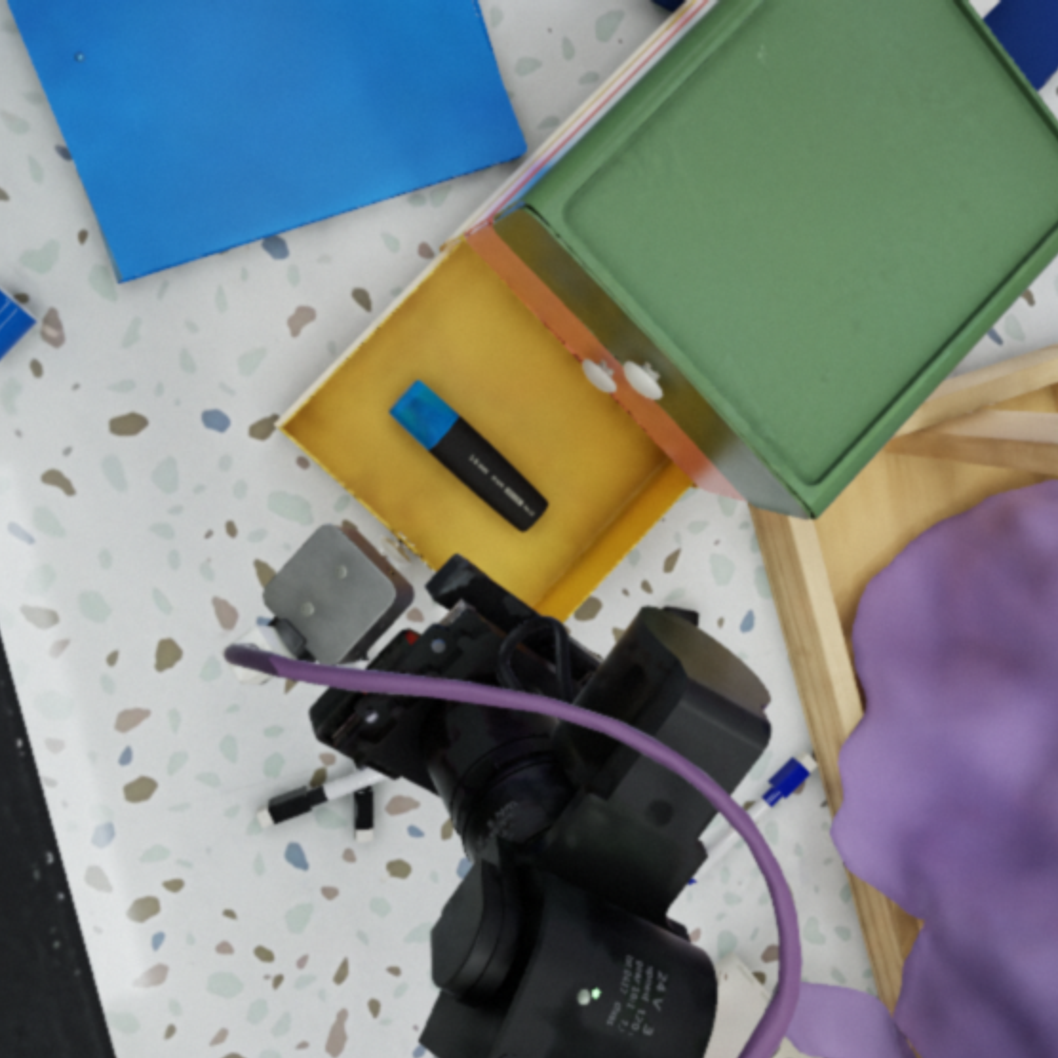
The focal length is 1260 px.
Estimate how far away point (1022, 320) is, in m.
0.814
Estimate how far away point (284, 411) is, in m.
0.701
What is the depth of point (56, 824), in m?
0.698
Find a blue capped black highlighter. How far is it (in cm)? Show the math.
Position in the image: (497, 476)
Endpoints: (445, 434), (538, 519)
Span in the image = sqrt((538 - 445)^2 + (519 - 434)^2) = 126 px
Real span: about 7.3 cm
Depth = focal length * real span / span in the image = 1260 * 7.3 / 126 = 73.0 cm
